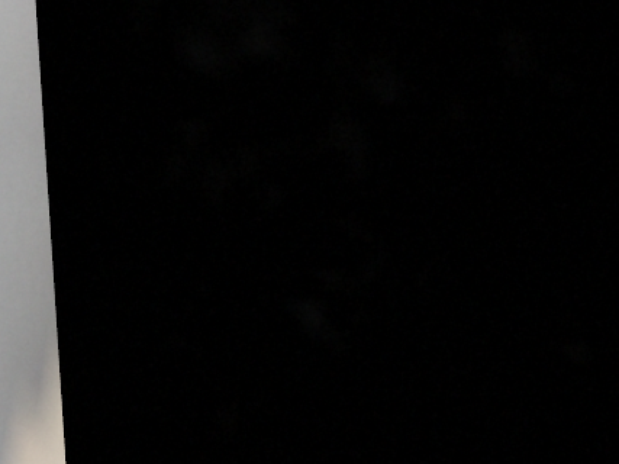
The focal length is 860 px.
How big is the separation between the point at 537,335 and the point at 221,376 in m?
0.859

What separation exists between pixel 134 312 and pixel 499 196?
0.997 meters

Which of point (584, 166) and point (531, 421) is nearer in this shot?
point (584, 166)

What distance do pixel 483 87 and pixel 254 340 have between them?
0.881 m

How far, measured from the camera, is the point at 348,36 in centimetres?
207.3

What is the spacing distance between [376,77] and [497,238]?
0.529 metres

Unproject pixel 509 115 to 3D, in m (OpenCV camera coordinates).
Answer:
(0.498, -0.290, 2.143)

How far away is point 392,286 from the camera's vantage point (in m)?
2.263

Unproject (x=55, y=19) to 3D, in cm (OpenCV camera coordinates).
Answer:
(-60.5, -50.6, 203.5)

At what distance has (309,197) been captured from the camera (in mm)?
2185

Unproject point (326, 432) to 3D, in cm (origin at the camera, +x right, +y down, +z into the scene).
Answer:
(4.8, 55.7, 238.1)

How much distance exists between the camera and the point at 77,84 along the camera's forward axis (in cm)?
208.1

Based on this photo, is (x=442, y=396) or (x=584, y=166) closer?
(x=584, y=166)

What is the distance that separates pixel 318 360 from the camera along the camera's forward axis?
2.316m

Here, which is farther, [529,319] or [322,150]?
[529,319]

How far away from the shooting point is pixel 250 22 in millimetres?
2054

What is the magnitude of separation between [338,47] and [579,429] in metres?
1.254

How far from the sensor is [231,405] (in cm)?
234.5

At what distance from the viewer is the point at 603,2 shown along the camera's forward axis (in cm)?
207.3

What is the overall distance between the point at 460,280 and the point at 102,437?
3.503ft

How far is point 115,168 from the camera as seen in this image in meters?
2.144
